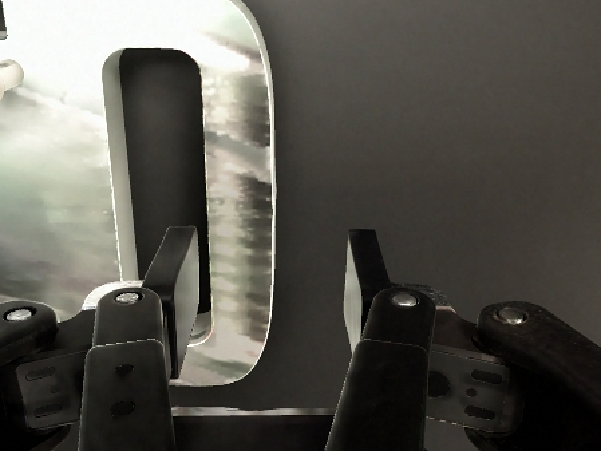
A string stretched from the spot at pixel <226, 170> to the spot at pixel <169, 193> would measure 0.033 metres.
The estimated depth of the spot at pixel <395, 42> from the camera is 0.199 metres.
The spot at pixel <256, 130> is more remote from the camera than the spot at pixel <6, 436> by 0.068 metres.
